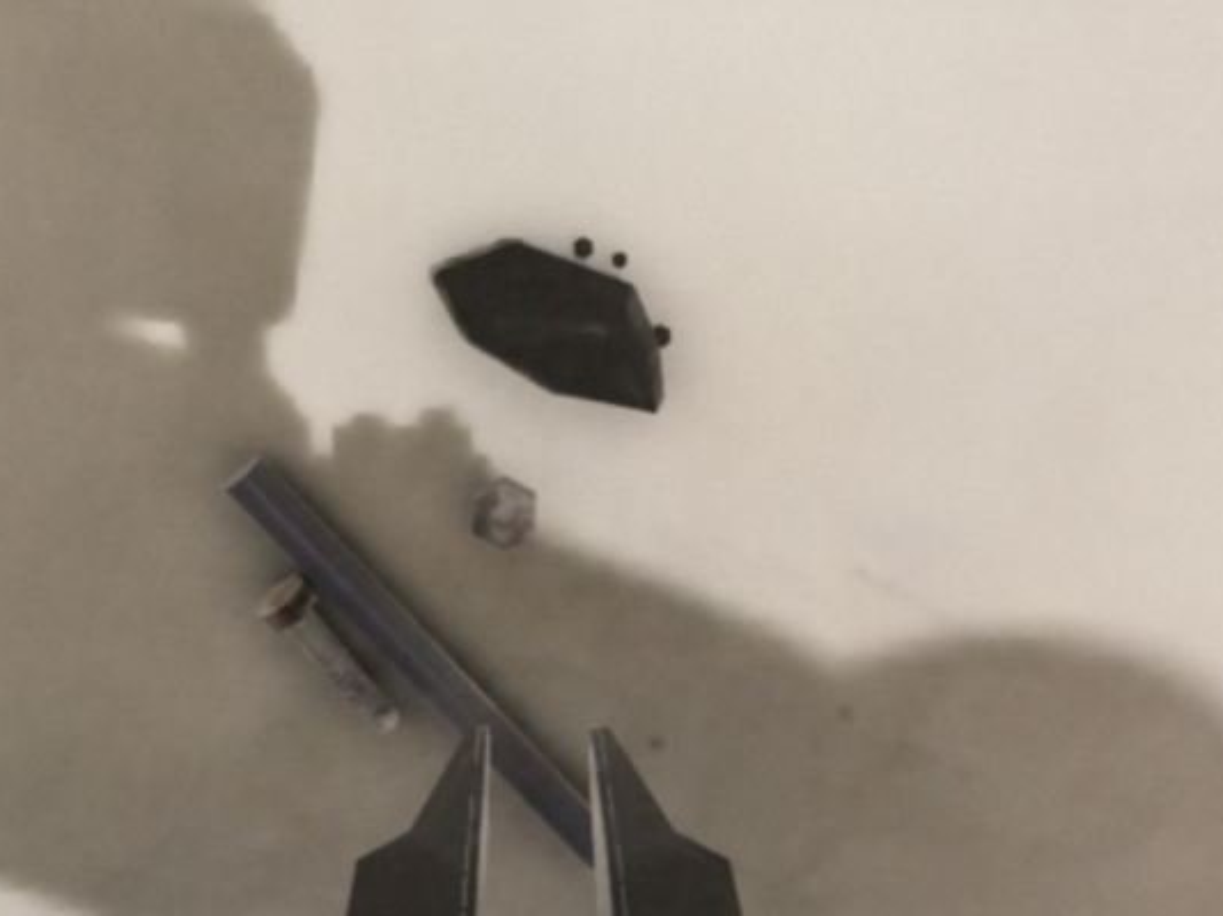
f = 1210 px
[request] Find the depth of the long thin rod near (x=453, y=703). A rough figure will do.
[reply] 22 cm, roughly.
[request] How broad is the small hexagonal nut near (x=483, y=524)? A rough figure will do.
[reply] Approximately 1 cm.
